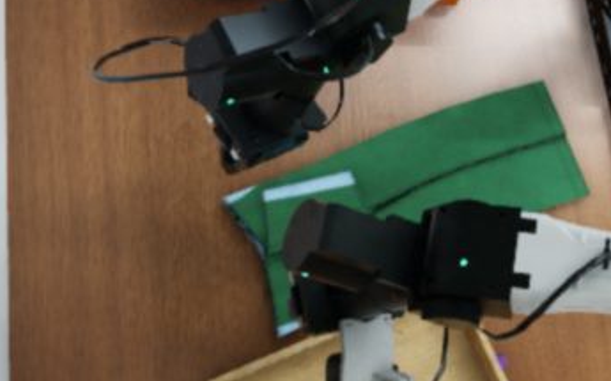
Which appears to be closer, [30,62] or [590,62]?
[30,62]

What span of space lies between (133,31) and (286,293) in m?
0.36

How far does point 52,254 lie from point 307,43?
1.269ft

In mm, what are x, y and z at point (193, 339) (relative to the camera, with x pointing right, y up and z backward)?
(-118, -159, -771)

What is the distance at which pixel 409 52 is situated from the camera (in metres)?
0.92

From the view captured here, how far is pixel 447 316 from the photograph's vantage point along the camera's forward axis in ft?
1.60

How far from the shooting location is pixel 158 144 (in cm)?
83.0

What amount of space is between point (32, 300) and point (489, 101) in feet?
1.89

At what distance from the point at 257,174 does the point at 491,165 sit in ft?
0.93

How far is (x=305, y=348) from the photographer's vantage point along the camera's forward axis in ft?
2.47

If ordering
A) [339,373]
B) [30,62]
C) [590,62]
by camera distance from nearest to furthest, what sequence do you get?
[339,373]
[30,62]
[590,62]

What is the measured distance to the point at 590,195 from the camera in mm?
895

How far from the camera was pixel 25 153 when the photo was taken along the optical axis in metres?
0.81

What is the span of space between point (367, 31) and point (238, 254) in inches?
13.80

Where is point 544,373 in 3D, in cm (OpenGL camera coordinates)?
(27.5, -21.0, -81.7)

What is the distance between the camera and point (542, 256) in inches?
18.59

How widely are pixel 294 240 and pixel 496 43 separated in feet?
1.71

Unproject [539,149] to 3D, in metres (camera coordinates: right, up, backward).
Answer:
(0.289, 0.050, -0.892)

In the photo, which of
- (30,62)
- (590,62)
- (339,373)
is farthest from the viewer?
(590,62)

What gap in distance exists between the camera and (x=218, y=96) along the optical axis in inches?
21.81

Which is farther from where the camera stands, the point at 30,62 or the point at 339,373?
the point at 30,62

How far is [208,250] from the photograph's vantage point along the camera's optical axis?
0.80 m
